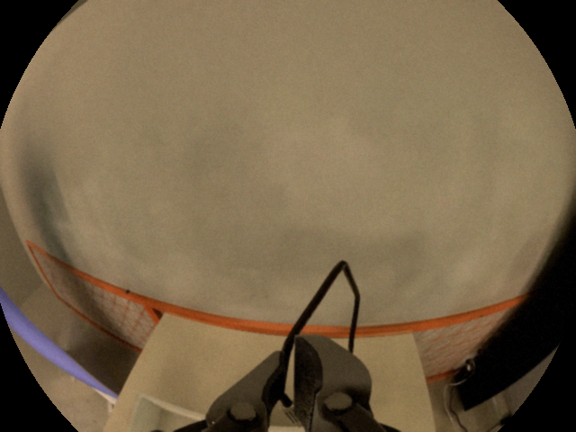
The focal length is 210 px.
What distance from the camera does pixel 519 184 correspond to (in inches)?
11.01

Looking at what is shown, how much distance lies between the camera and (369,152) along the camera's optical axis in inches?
12.55

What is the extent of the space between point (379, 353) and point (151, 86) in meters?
0.829

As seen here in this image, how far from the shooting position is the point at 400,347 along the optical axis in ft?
1.452

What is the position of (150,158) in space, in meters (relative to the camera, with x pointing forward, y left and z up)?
(0.361, 0.291, 0.121)

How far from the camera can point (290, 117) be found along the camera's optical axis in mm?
308

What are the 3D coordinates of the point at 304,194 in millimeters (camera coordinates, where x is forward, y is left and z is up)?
(367, -30, 38)

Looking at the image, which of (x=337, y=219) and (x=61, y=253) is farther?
(x=61, y=253)

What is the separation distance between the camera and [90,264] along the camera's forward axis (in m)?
0.602

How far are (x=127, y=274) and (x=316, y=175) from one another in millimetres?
719

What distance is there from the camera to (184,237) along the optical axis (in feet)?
1.455

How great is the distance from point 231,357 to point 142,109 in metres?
0.629

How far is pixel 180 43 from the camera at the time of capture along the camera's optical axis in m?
0.250

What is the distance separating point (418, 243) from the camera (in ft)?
1.270

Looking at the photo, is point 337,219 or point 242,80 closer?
point 242,80

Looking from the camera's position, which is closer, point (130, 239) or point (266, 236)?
point (266, 236)

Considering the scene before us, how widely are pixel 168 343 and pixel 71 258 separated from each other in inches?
31.86
